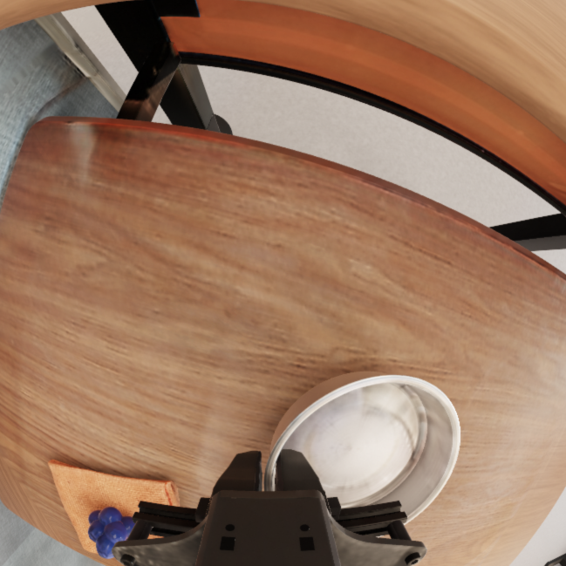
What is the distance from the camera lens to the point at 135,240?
16.4 centimetres

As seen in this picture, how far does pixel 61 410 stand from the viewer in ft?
0.534

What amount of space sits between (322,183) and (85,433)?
0.230 meters

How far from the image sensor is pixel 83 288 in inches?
6.39

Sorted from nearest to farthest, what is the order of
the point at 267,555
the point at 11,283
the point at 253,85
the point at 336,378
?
the point at 267,555 < the point at 336,378 < the point at 11,283 < the point at 253,85

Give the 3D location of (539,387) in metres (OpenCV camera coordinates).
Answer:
(0.217, 0.084, 0.180)

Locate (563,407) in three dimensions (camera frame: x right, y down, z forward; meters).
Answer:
(0.271, 0.113, 0.184)

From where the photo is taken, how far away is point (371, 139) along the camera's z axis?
0.802 metres

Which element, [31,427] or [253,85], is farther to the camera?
[253,85]

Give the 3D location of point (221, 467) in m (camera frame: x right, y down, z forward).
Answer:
(-0.039, 0.120, 0.169)

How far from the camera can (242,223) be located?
16.6 centimetres

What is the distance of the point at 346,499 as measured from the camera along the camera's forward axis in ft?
0.470

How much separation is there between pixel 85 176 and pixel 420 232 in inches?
8.50

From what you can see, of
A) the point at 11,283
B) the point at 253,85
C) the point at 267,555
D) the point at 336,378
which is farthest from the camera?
the point at 253,85

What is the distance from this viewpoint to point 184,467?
0.168 metres

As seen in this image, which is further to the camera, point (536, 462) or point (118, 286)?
point (536, 462)

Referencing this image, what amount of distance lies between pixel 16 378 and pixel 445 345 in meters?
0.312

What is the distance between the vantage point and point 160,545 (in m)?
0.060

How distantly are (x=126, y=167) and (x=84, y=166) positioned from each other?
1.37 inches

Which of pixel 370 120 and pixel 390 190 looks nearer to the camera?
pixel 390 190

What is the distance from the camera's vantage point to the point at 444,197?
81.6cm

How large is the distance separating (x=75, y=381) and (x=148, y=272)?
0.095 m

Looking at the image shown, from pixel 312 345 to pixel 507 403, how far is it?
0.554 feet
